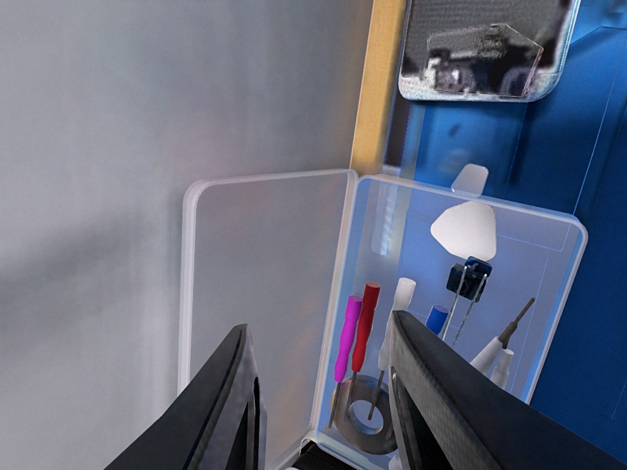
Prompt: Depth of the purple screwdriver at 352,315 from the viewer?
[A] 16.5 centimetres
[B] 23.2 centimetres
[C] 32.7 centimetres
Response: [B] 23.2 centimetres

Prompt: Estimate the camera's range to the white triangular pick at 470,219.
[A] 9.3 centimetres
[B] 19.7 centimetres
[C] 4.4 centimetres
Response: [B] 19.7 centimetres

Prompt: Note to self: check how much farther point 594,51 is from the camera than point 564,48.
[A] 4.7 centimetres
[B] 23.9 centimetres
[C] 13.9 centimetres
[D] 8.1 centimetres
Response: [A] 4.7 centimetres

Prompt: Kindly provide the distance between the purple screwdriver at 352,315 and the white triangular pick at 470,219.
[A] 8.3 centimetres
[B] 3.2 centimetres
[C] 5.2 centimetres
Response: [A] 8.3 centimetres

Prompt: How much distance separates the camera from point 495,143?
[A] 72.5 centimetres
[B] 10.1 centimetres
[C] 19.5 centimetres
[D] 37.6 centimetres
Response: [C] 19.5 centimetres

